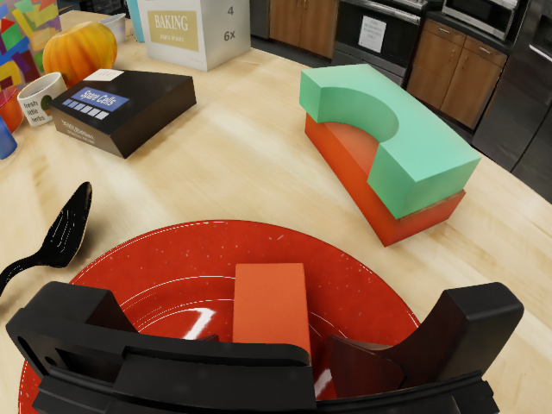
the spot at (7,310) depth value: 15.6 cm
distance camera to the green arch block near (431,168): 15.5 cm
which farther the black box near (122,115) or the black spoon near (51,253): the black box
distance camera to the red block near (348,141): 22.7 cm
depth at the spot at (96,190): 24.1 cm
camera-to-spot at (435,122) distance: 18.8 cm
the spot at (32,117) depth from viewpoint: 30.7 cm
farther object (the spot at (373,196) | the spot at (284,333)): the spot at (373,196)
